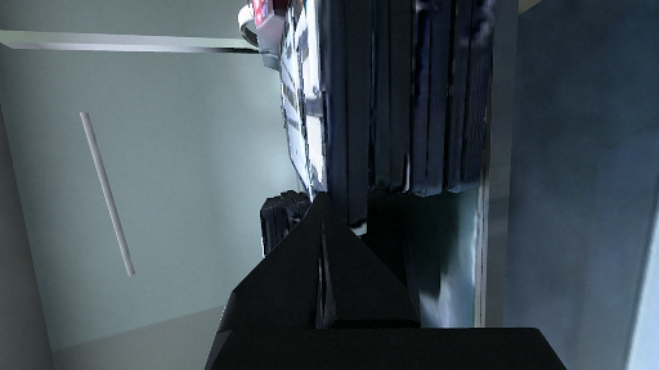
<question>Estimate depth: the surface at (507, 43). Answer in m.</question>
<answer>0.126 meters</answer>
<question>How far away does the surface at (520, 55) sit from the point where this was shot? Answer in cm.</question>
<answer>22.1 centimeters</answer>
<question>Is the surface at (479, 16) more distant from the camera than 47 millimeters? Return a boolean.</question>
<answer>true</answer>
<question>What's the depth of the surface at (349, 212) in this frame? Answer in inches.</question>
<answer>4.9 inches</answer>
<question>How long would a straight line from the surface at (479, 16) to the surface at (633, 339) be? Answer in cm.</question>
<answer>30.0 centimeters</answer>
